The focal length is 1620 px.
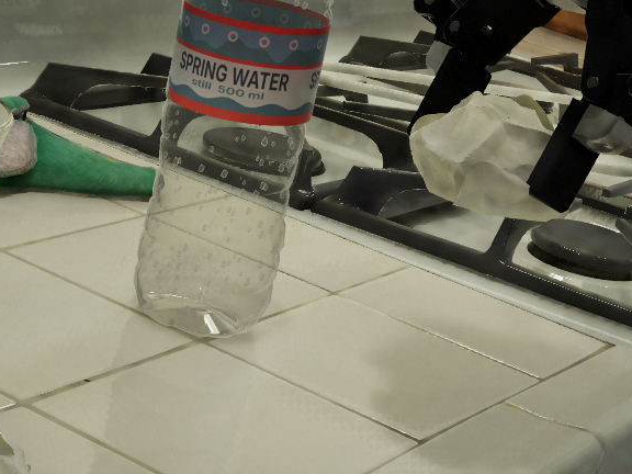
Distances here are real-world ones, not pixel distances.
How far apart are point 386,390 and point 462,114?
0.138m

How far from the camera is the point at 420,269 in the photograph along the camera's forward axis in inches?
32.73

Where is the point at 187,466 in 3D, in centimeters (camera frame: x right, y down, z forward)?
(-4.4, 7.9, 55.7)

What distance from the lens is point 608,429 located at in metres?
0.672

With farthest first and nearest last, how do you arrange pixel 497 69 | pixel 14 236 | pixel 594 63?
pixel 497 69 → pixel 14 236 → pixel 594 63

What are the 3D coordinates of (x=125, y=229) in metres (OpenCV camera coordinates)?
(-0.092, -0.003, 0.783)

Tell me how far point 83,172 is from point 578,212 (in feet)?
1.295

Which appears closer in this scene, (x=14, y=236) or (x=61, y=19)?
(x=14, y=236)

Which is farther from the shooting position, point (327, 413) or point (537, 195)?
point (327, 413)

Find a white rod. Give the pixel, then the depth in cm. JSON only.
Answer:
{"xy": [352, 86], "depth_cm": 112.1}

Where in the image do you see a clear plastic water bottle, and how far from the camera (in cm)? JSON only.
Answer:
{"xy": [238, 228], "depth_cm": 65.4}

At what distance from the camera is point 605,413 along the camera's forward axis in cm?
68.8

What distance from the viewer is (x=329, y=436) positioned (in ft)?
1.994

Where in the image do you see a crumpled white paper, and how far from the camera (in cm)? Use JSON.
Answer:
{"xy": [481, 179], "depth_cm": 56.5}

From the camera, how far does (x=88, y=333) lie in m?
0.650

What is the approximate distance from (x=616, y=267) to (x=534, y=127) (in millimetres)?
376

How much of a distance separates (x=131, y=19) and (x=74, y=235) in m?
0.467

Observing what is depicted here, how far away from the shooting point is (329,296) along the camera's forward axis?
75.8cm

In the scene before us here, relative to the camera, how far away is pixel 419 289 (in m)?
0.798

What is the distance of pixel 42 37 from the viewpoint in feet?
3.659
